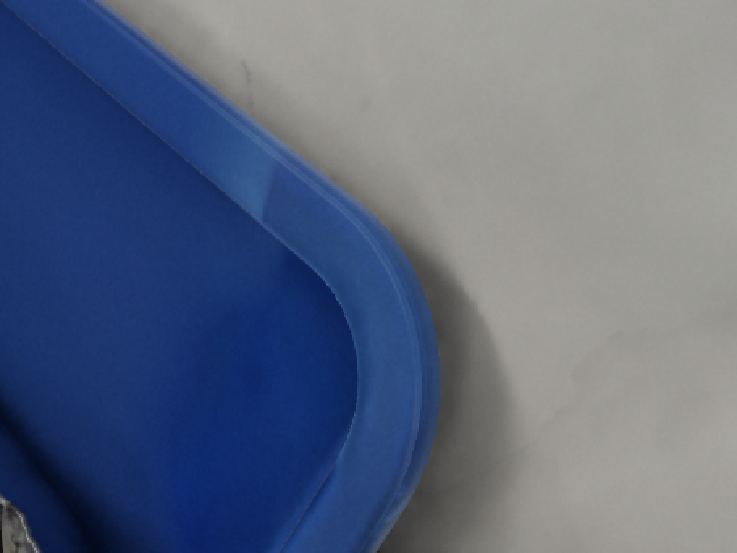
[INFO] Aim at the spot at <223, 537> image vertical direction: Down.
[INFO] the spot at <398, 443> distance from fingertips: 0.085 metres.
[INFO] the spot at <223, 537> sideways distance from gripper: Left: 0.064 metres.
[INFO] the spot at <223, 278> left or right of hand: Left.
[INFO] the spot at <223, 278> approach depth from fingertips: 0.146 metres.
[INFO] the spot at <223, 537> offset from the jaw tips along pointing direction: 0.130 metres.
